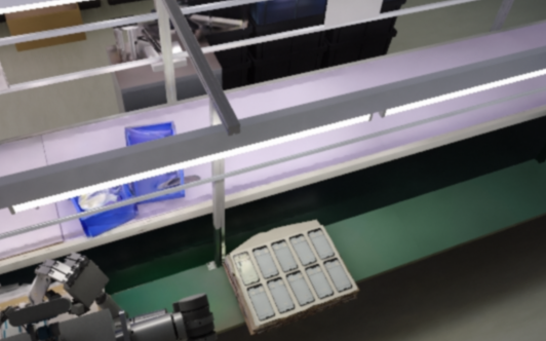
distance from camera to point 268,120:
1.71m
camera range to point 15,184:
1.49m
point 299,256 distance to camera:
2.53m
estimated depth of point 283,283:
2.43m
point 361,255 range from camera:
2.66m
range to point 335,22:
2.69m
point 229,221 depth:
2.75m
